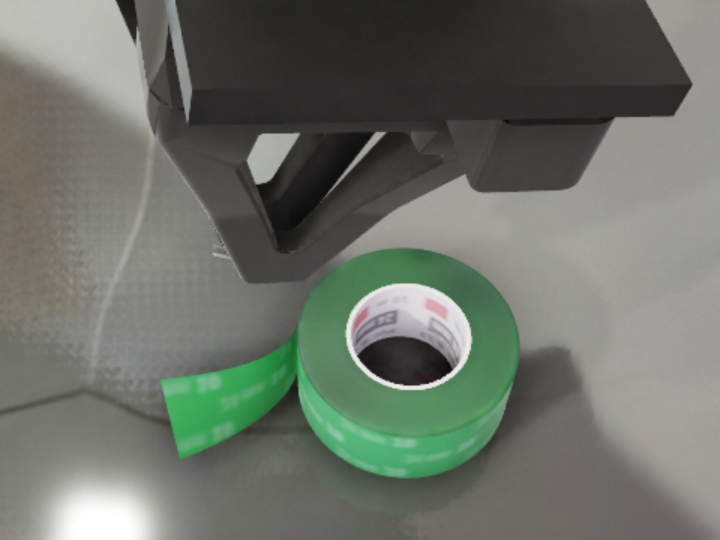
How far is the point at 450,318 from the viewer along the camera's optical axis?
27.3 cm

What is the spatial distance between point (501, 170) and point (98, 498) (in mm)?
150

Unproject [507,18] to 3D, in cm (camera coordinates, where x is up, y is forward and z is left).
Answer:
(3.3, 14.2, -1.9)

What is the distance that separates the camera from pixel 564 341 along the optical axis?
0.957 ft

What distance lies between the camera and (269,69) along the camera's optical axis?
12.7cm

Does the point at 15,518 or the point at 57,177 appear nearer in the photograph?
the point at 15,518

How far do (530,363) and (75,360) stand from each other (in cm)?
11.9

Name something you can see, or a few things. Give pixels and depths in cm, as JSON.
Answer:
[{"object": "green tape roll", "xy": [362, 411], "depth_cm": 25.1}]

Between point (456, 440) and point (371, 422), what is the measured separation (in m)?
0.021

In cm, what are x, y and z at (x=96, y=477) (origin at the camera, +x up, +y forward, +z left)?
(-5.1, 26.4, 6.4)

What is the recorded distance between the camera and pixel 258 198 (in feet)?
0.680

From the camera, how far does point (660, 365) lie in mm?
289

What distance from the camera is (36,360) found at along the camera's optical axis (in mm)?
282

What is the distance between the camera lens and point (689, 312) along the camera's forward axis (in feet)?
0.980

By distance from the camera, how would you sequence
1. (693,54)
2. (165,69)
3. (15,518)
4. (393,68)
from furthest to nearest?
1. (693,54)
2. (15,518)
3. (165,69)
4. (393,68)

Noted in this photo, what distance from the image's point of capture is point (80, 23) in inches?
14.01

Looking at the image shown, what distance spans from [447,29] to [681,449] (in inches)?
6.71

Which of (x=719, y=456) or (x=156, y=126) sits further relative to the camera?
(x=719, y=456)
